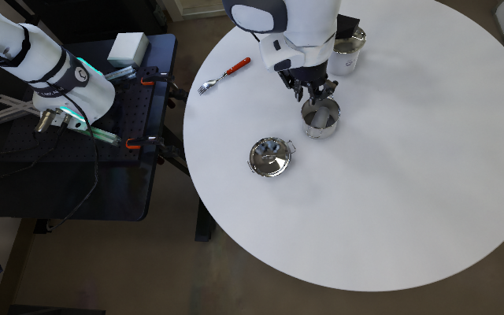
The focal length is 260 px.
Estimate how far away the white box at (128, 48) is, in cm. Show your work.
Physical size: about 11.4 cm
Endpoints: (122, 66), (134, 33)
Size in pixels = sqrt((134 - 122)^2 + (66 - 33)^2) = 35 px
Distance from the camera = focal length * physical size / size in pixels = 260 * 11.4 / 35 = 84.7 cm
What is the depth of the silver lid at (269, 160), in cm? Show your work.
Physical size: about 10.1 cm
Endpoints: (269, 137), (269, 177)
Size in pixels = 177 - 137 = 40 px
Distance from the camera = focal length * physical size / size in pixels = 260 * 10.1 / 40 = 65.7 cm
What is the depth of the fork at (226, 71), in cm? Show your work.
Physical size: about 18.9 cm
Endpoints: (198, 91), (249, 57)
Size in pixels = sqrt((249 - 198)^2 + (91 - 57)^2) = 61 px
Distance from the camera = focal length * physical size / size in pixels = 260 * 18.9 / 61 = 80.6 cm
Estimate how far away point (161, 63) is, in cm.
81.9
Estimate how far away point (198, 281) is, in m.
1.310
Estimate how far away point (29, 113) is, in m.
0.813
